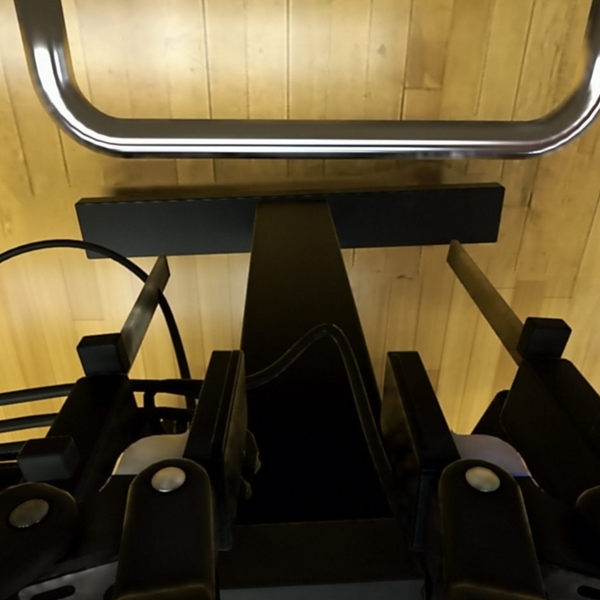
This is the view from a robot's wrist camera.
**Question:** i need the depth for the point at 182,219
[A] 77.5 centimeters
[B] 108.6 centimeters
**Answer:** [A] 77.5 centimeters

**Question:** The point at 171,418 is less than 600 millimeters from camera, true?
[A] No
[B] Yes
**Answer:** [B] Yes

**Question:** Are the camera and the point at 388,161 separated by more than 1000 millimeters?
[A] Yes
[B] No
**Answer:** [B] No

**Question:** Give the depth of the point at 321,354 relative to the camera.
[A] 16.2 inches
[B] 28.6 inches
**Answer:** [A] 16.2 inches

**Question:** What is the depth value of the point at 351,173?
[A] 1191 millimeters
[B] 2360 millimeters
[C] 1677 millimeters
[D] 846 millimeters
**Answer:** [D] 846 millimeters

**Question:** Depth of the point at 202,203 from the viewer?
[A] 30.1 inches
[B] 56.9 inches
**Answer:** [A] 30.1 inches

